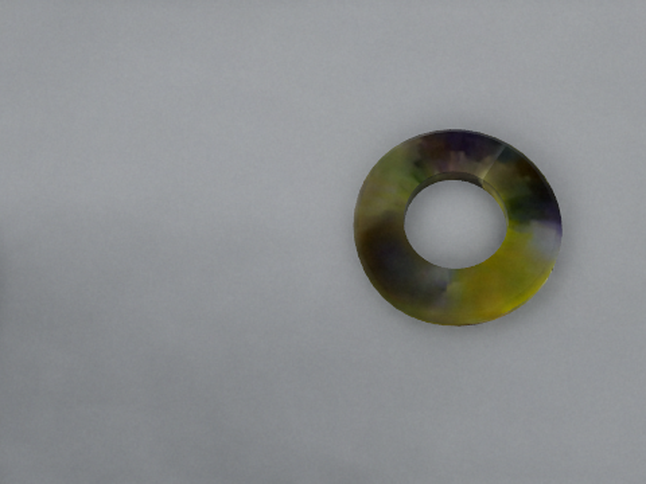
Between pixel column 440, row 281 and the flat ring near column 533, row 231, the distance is 1.8 centimeters.
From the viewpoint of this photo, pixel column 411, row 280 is 14.8 centimeters away.
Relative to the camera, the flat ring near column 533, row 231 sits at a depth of 14.7 centimeters.
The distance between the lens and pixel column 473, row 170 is 15.2 centimeters.
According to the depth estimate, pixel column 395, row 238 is 15.1 centimeters from the camera.
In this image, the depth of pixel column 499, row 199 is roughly 15.1 centimeters.
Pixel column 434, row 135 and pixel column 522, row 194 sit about 2.0 centimeters from each other.
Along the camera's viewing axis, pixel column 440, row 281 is 14.7 centimeters out.
